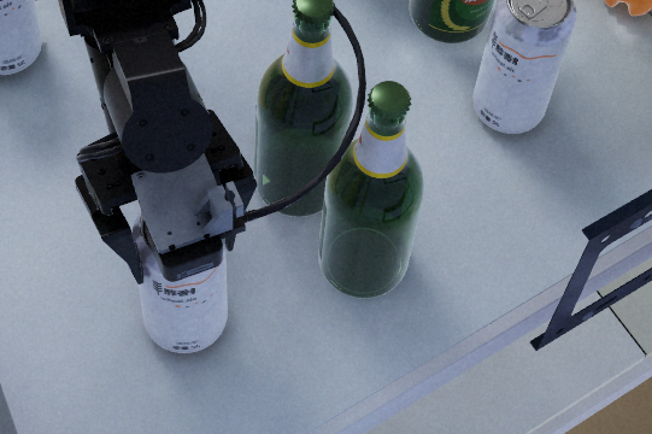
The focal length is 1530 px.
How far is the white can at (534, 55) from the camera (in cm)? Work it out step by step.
Physical size ≈ 6.5 cm
Edge pixels: (487, 40), (561, 65)
Size in the image = √((561 − 487)² + (65 − 40)²) = 78 px
Distance from the camera = focal length × physical size ÷ size in the image = 1530 × 6.5 ÷ 78 = 127.5 cm
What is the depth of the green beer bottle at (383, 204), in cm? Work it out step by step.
Physical size ≈ 7.4 cm
Edge pixels: (324, 197), (420, 209)
Size in the image = √((420 − 324)² + (209 − 197)²) = 97 px
Distance from the camera = focal length × physical size ÷ size in the image = 1530 × 7.4 ÷ 97 = 116.7 cm
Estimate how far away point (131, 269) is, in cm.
109.5
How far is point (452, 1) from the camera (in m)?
1.342
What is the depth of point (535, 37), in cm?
123.1
